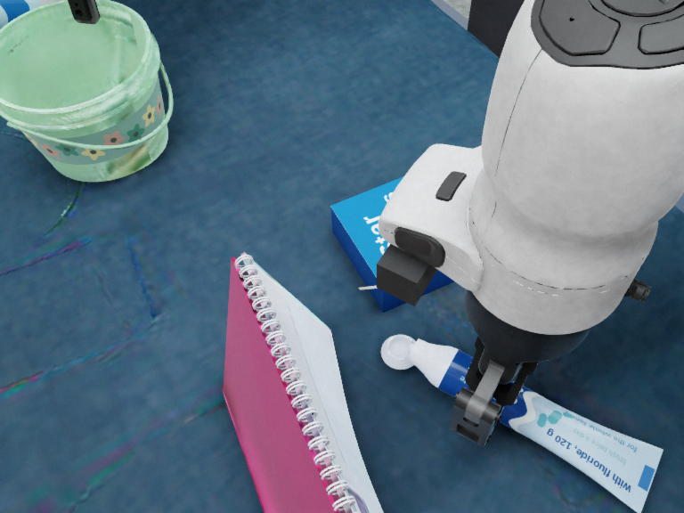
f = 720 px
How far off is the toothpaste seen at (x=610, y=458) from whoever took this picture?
52.0 cm.
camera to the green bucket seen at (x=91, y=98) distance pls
74.6 cm.
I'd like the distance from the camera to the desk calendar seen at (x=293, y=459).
41.5 cm.
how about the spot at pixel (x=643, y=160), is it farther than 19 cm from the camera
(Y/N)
Y.
